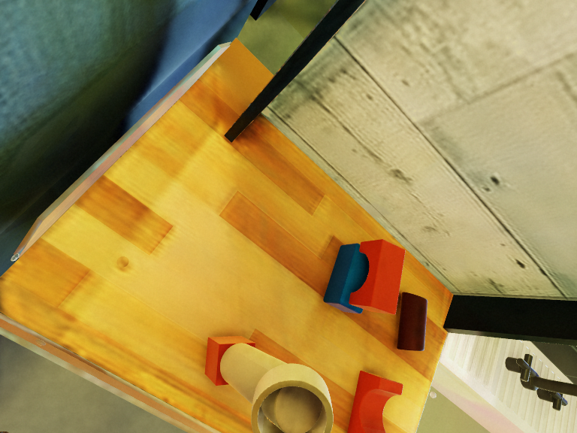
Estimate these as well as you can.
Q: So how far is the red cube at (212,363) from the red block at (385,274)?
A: approximately 0.159 m
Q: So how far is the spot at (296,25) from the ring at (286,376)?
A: approximately 1.146 m
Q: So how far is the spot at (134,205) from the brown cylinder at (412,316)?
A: approximately 0.288 m
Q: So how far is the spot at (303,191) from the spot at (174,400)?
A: approximately 0.210 m
